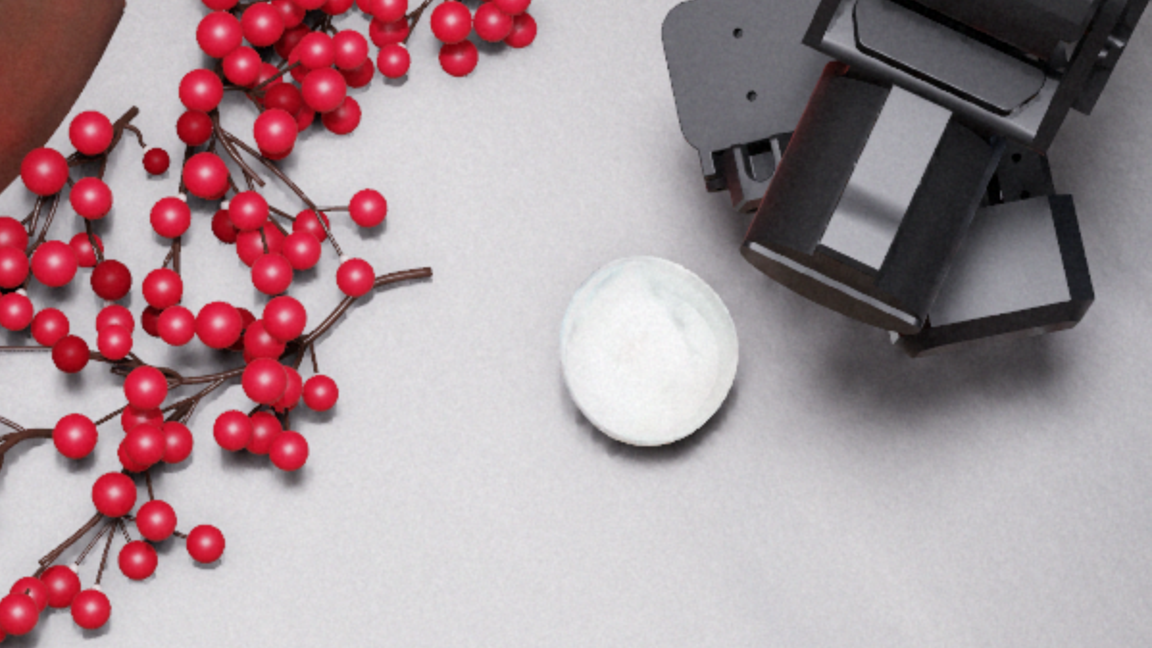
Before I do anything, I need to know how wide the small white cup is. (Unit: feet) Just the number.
0.2
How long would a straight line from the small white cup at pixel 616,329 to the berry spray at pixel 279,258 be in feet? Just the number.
0.4
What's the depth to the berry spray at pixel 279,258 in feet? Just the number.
5.2
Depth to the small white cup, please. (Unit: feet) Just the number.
5.2
